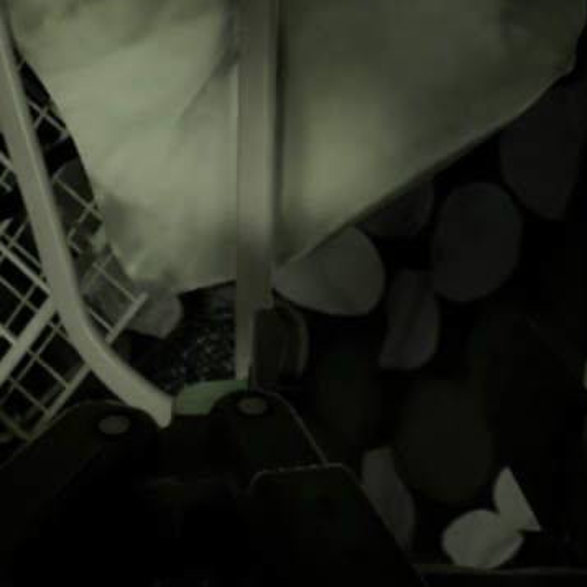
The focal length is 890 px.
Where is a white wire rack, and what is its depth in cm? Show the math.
Location: (60, 402)
Endpoints: (18, 375), (60, 407)
Size in pixels = √((60 − 18)² + (407 − 375)²) = 53 px
Real size ≈ 3.4 cm
Distance from the camera = focal length × real size ÷ size in pixels = 890 × 3.4 ÷ 53 = 57.1 cm
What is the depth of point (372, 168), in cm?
27.3
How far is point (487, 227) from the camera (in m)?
0.595
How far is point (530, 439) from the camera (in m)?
0.144
